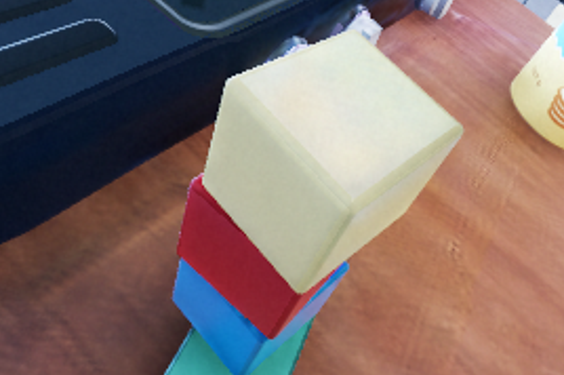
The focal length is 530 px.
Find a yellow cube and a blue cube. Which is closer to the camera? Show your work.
Yellow cube: pixel (363, 129), depth ~ 8.3 cm
Blue cube: pixel (228, 333), depth ~ 12.5 cm
Compare the depths: 8.3 < 12.5
Answer: yellow cube
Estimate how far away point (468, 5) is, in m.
0.367
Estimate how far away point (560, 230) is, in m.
0.255
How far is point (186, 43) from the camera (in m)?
0.188
